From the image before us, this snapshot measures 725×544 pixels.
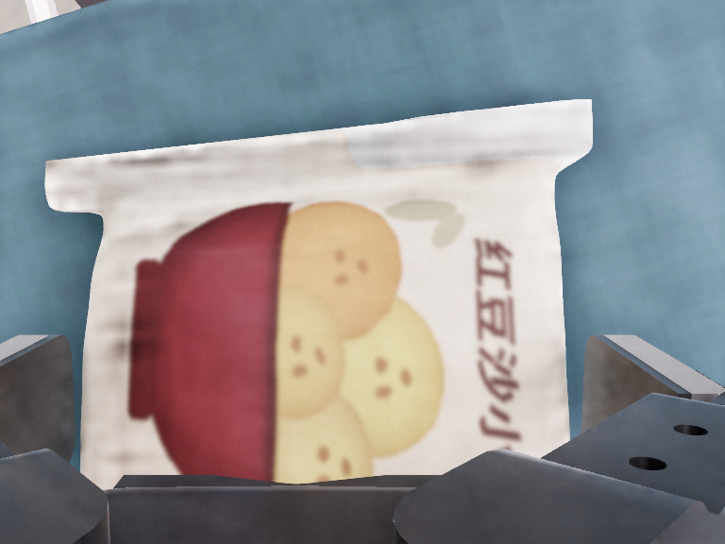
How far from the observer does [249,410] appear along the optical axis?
119mm

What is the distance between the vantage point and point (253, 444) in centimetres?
11.9

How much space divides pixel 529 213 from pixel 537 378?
0.090ft

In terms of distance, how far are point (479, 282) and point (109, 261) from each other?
6.1 cm

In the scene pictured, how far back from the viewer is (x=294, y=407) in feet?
0.392

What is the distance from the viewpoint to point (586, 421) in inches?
4.96

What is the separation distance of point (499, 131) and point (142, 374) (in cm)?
7.5

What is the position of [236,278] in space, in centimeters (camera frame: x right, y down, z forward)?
(-2.0, 0.1, 12.2)

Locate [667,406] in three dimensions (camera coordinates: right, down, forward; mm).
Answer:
(26, 11, 65)

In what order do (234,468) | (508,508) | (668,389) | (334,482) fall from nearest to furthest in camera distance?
(508,508)
(334,482)
(668,389)
(234,468)

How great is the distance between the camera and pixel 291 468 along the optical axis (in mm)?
119

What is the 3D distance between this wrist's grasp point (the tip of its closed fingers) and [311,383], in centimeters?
1.4

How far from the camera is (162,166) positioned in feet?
0.439

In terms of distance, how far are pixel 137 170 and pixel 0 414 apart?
4.9 centimetres

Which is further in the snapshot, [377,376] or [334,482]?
[377,376]

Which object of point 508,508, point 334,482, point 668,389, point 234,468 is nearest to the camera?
point 508,508

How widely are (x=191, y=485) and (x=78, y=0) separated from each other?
1.380 feet

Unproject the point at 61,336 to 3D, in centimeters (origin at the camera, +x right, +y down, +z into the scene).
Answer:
(-4.8, 1.0, 12.3)

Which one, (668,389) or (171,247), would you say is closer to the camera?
(668,389)

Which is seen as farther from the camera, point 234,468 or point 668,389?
point 234,468

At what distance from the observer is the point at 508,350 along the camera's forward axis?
0.122m

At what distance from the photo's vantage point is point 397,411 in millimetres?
120

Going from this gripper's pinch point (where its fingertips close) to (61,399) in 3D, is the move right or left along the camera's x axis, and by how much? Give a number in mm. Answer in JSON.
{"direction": "left", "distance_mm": 43}

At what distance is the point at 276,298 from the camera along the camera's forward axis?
12.2cm

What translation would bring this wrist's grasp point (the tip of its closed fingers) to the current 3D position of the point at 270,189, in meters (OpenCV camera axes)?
(-0.010, -0.034, 0.000)

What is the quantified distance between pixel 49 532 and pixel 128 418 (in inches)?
3.47
